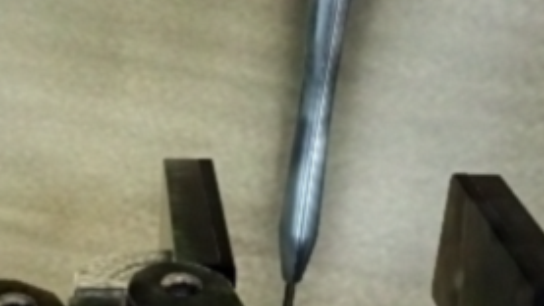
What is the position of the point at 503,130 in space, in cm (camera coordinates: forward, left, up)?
(22.0, -4.3, 0.4)

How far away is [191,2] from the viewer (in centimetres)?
20.4

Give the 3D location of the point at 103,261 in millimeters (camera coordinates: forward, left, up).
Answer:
(139, 21, -13)

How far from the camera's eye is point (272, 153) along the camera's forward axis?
216mm

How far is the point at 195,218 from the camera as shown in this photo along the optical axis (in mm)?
147

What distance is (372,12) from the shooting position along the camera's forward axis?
0.21m

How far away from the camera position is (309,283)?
22.7 cm

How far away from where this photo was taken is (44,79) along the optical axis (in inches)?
8.09

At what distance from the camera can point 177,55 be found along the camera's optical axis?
20.7cm

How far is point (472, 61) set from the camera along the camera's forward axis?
0.21 m

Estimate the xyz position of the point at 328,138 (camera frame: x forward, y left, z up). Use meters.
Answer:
(0.216, -0.011, 0.003)

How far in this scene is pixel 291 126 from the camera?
21.5 centimetres
